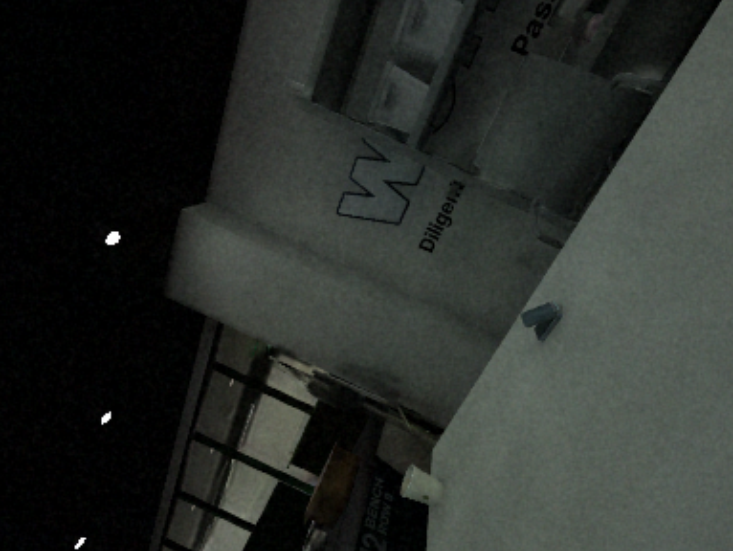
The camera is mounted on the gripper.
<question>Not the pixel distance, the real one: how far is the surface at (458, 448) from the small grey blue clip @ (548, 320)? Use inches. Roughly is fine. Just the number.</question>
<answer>15</answer>
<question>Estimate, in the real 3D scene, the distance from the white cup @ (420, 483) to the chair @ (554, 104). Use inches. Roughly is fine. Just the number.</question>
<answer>52</answer>
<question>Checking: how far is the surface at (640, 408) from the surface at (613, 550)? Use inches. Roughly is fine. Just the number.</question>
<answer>6</answer>
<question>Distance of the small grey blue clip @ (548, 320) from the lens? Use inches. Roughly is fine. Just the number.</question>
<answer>25</answer>
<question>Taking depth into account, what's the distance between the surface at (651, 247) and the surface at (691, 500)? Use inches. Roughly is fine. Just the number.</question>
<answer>13</answer>
